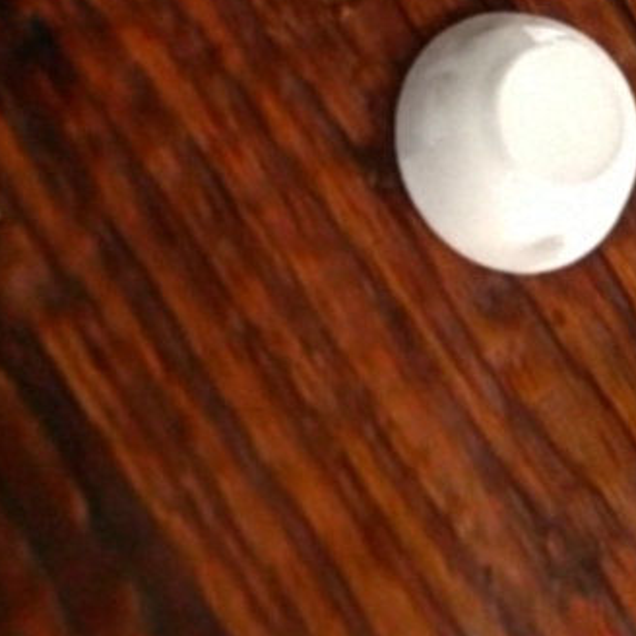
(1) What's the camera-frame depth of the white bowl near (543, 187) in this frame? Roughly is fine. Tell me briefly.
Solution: About 0.23 m from the camera.
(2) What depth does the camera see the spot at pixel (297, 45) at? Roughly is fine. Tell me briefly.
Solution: It's 0.25 m away.
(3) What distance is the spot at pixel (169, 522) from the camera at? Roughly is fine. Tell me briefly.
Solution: About 0.23 m from the camera.
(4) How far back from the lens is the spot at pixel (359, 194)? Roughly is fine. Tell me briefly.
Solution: Maybe 0.25 m.
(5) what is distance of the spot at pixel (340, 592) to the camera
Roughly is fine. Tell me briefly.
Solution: It's roughly 0.23 m from the lens.
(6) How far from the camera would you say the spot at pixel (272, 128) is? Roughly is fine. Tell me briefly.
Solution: About 0.25 m.
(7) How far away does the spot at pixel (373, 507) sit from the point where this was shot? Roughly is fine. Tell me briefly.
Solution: 0.24 m.
